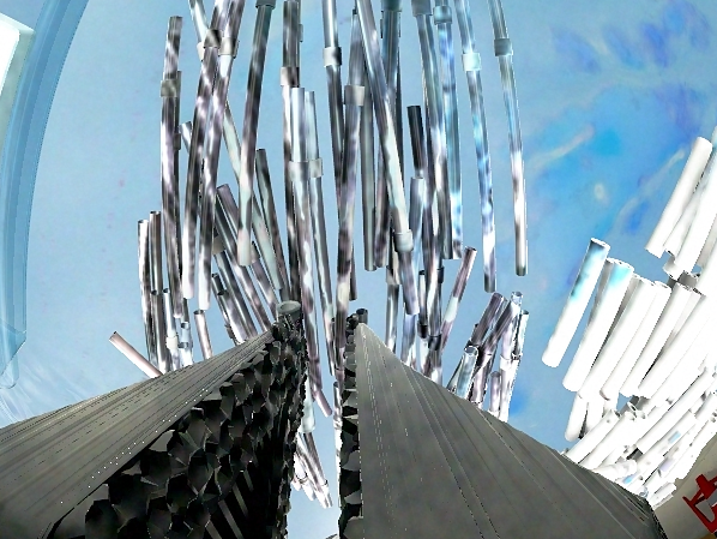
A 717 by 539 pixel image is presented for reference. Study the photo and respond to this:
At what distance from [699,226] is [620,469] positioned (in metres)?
0.09

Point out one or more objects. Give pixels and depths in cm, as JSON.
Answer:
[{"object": "white sleeve", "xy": [680, 424], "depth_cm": 10.1}, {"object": "metal rod", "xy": [499, 31], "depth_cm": 7.0}]

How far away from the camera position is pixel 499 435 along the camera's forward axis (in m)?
0.03

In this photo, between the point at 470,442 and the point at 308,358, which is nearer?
the point at 470,442

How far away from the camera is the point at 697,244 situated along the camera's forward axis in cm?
7.7

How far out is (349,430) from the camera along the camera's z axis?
3.4 centimetres

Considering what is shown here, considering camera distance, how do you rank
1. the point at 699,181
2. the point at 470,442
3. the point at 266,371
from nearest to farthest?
the point at 470,442 → the point at 266,371 → the point at 699,181

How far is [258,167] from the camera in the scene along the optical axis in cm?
8.2

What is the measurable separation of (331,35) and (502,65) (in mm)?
39

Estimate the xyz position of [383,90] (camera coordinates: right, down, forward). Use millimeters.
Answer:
(5, -34, 66)

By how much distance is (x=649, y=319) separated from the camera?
0.288ft

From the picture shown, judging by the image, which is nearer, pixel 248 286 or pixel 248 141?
pixel 248 141

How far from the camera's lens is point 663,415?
10.8cm

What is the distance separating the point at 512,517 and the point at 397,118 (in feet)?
0.24

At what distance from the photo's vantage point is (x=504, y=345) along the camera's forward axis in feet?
0.33

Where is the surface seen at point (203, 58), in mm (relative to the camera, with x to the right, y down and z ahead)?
(-33, -45, 68)

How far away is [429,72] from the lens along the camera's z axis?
2.83 inches

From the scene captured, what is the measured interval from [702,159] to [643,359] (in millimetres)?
67
